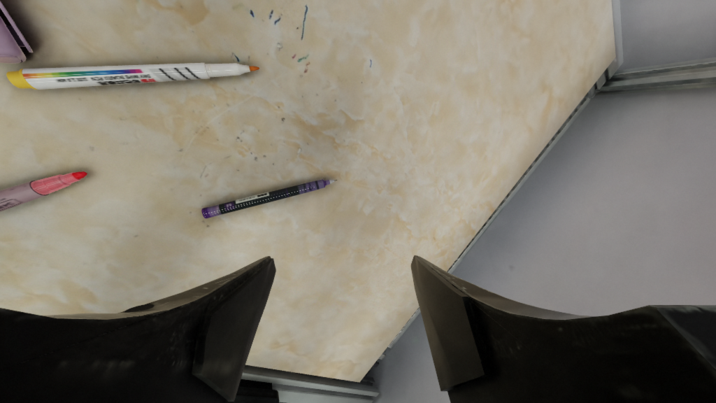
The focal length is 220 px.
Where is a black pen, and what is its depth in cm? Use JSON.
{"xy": [257, 201], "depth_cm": 20.3}
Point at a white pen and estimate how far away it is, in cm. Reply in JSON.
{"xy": [54, 74], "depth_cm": 13.2}
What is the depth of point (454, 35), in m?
0.239
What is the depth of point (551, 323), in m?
0.049
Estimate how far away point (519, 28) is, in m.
0.270
